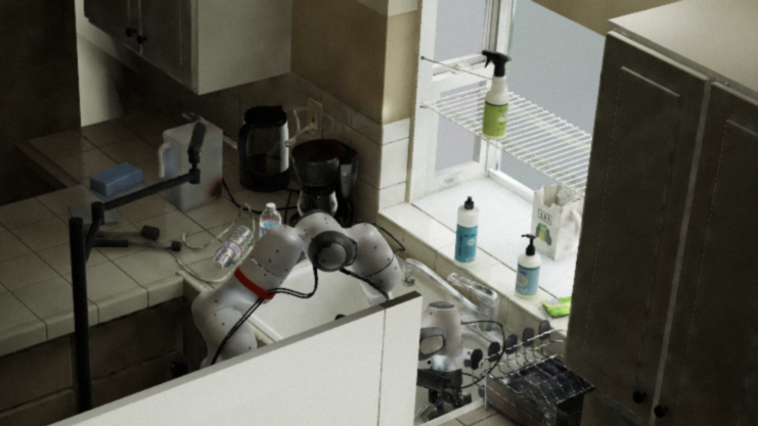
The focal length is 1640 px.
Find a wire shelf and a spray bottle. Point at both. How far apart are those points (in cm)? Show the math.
Wire shelf: at (536, 122), depth ≈ 476.4 cm
Spray bottle: at (496, 122), depth ≈ 456.3 cm
Difference in the image plane ≈ 11.6 cm
Depth difference = 476.4 - 456.3 = 20.1 cm
Distance = √(difference in the image plane² + depth difference²) = √(11.6² + 20.1²) = 23.2 cm
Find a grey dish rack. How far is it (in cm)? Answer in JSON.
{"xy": [513, 403], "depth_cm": 410.1}
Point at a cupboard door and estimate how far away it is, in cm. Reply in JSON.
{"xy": [169, 49], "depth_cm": 483.5}
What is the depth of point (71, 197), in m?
4.967
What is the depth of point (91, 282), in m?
4.569
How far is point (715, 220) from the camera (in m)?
3.229
